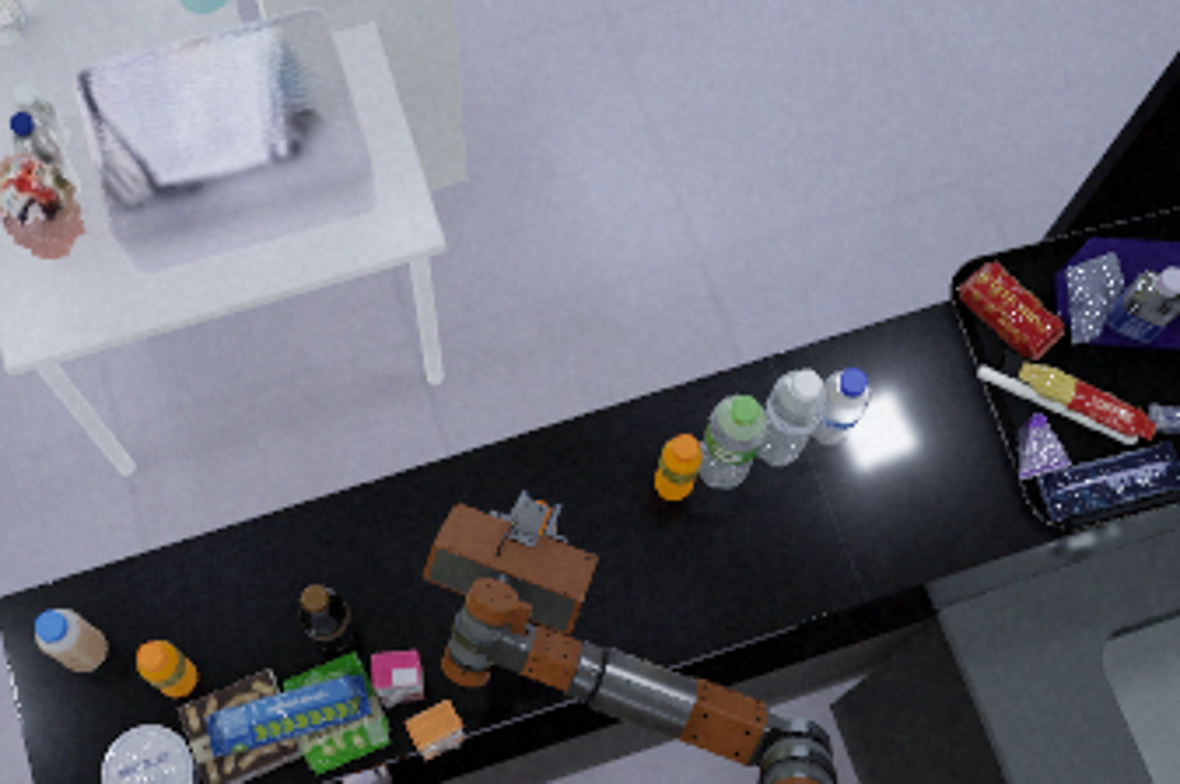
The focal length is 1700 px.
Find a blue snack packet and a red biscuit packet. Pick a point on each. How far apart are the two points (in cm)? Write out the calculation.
Blue snack packet: at (334, 698), depth: about 186.7 cm
Red biscuit packet: at (985, 285), depth: about 205.4 cm
Gap across the image: about 89.5 cm
Depth gap = 205.4 - 186.7 = 18.7 cm
Distance = sqrt(gap across the image^2 + depth gap^2) = sqrt(89.5^2 + 18.7^2) = 91.4 cm
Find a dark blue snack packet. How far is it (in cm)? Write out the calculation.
Position in the image: (1101, 477)
Edge pixels: (1043, 499), (1179, 464)
Size in the image = sqrt((1179 - 1043)^2 + (499 - 464)^2) = 140 px
True size: about 16.9 cm
Distance = focal length * true size / size in the image = 1700 * 16.9 / 140 = 205.2 cm
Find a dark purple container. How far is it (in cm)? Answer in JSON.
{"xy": [1139, 253], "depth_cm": 208.5}
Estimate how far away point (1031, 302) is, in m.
2.049
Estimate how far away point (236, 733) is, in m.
1.854
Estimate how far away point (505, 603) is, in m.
1.516
